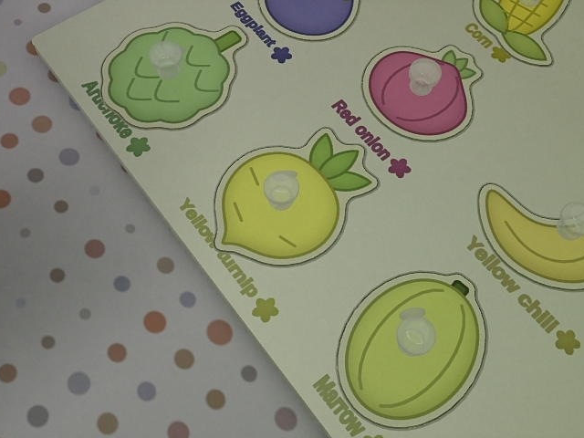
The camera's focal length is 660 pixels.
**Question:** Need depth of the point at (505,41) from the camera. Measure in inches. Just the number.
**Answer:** 10.7

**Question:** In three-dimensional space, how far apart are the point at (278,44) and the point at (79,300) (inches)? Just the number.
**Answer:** 5.0

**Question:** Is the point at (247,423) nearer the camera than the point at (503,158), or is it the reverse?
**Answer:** point at (247,423)

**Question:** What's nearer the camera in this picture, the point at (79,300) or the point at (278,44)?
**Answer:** point at (79,300)

